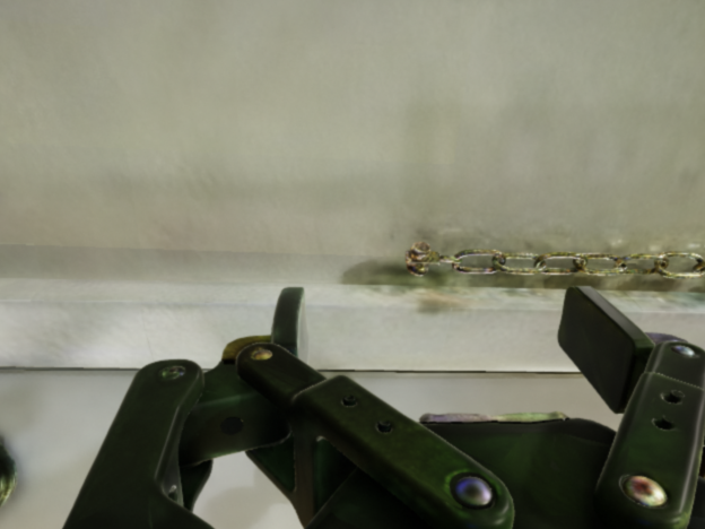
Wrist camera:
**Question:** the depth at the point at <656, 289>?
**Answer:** 249 mm

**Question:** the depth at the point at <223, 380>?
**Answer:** 112 mm

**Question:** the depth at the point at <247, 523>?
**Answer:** 305 mm

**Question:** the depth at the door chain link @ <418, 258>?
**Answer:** 215 mm

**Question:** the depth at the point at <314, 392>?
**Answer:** 93 mm

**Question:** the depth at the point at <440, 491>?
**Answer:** 72 mm

